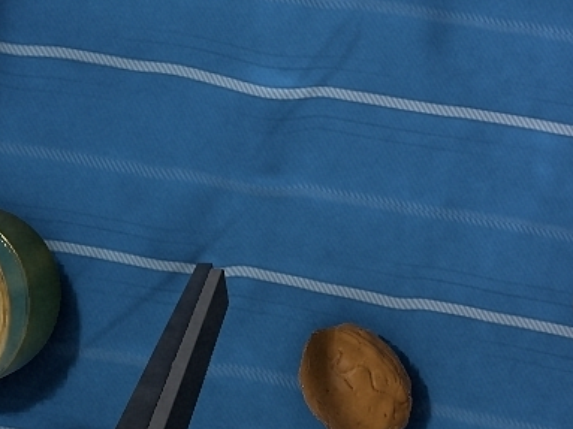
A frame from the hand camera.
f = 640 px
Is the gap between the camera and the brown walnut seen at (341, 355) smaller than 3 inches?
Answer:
No
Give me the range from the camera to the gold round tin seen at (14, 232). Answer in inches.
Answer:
That's 9.5 inches.
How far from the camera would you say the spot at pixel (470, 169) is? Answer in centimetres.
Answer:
21.9 centimetres.
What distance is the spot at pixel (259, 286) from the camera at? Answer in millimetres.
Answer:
It's about 237 millimetres away.
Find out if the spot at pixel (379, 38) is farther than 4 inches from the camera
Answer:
Yes
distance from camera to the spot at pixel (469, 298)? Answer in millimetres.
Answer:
The spot at pixel (469, 298) sits about 222 millimetres away.
